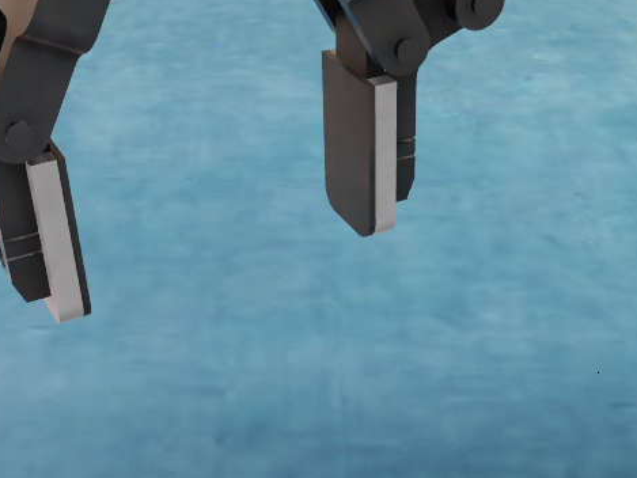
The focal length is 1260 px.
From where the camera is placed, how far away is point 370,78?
0.26 m

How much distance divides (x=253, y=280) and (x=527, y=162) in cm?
14.3

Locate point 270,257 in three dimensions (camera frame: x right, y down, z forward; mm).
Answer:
(-18, 7, 481)

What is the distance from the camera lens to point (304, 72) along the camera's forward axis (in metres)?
0.63

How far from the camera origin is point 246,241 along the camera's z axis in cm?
49.2

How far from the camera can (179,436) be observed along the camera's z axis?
1.289 ft

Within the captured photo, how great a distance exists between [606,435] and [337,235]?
149 mm

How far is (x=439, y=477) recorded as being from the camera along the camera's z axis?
0.37 metres

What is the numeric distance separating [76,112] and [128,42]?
0.08m

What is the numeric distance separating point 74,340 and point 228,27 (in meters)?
0.28

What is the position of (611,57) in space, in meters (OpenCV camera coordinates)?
(0.147, -0.091, 0.630)

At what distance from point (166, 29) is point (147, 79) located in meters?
0.06

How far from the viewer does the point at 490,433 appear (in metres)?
0.39

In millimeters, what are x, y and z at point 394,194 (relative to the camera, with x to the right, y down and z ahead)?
(17, -10, 276)

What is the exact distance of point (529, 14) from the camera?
0.68 metres

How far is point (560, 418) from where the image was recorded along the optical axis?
392mm

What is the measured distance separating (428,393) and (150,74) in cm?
28.6

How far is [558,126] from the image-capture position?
0.57 metres
